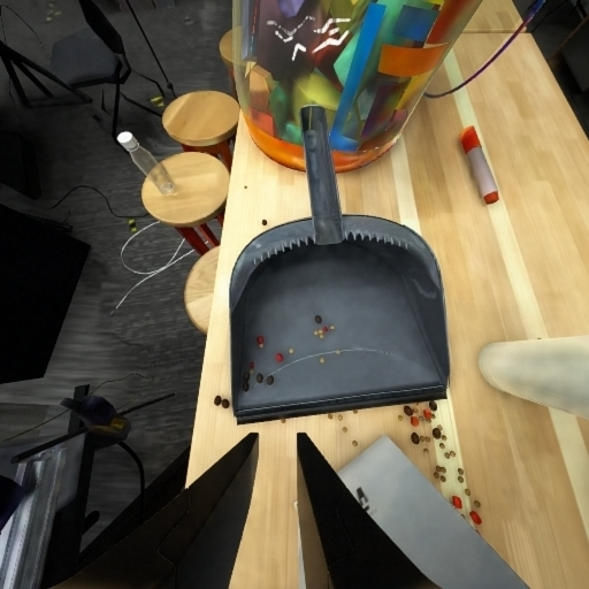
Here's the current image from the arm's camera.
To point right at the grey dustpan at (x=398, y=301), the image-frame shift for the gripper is up.
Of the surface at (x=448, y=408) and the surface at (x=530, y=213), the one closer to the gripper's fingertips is the surface at (x=448, y=408).
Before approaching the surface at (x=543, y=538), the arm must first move 10 in right and 6 in down.
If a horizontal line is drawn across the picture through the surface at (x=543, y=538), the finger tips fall above it.
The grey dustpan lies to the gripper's right.
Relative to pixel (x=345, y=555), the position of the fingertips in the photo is higher.
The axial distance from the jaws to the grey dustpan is 6 in.
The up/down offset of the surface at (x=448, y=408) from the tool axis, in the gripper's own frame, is 2 in down.
